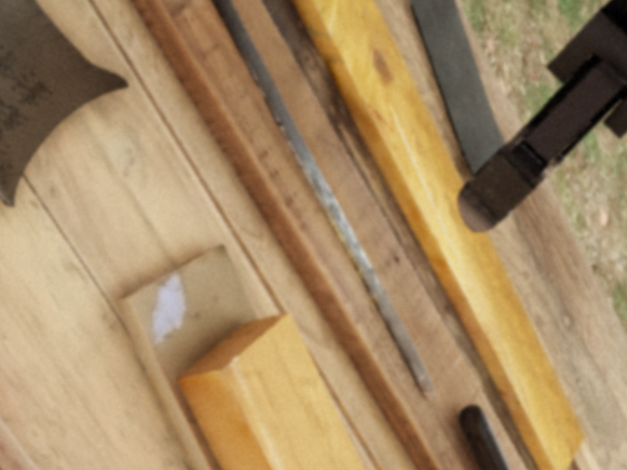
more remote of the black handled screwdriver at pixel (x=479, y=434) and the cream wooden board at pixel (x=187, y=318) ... The black handled screwdriver
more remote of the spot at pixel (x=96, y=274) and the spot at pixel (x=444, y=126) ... The spot at pixel (x=444, y=126)
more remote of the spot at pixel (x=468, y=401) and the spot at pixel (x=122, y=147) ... The spot at pixel (x=468, y=401)
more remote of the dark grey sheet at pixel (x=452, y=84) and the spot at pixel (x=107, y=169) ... The dark grey sheet at pixel (x=452, y=84)
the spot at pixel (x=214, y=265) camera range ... 65.2 centimetres
